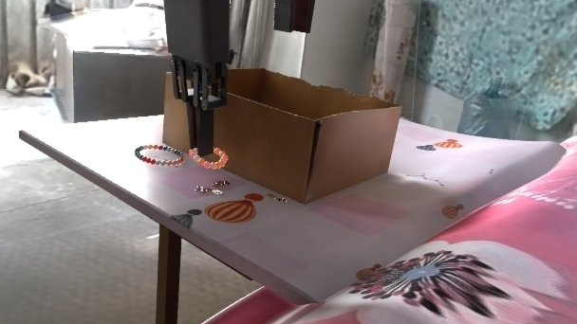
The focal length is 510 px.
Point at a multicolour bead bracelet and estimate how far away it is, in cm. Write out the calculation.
Pixel: (145, 147)
Endpoints: (133, 153), (184, 157)
Size in pixels = sqrt((184 - 133)^2 + (157 - 153)^2) = 51 px
Physical size ≈ 7.4 cm
Depth = focal length * physical size / size in pixels = 510 * 7.4 / 51 = 74.0 cm
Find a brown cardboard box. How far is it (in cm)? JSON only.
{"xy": [271, 114], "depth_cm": 66.8}
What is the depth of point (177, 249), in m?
0.980
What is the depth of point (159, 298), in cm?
100.3
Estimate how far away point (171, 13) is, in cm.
65.8
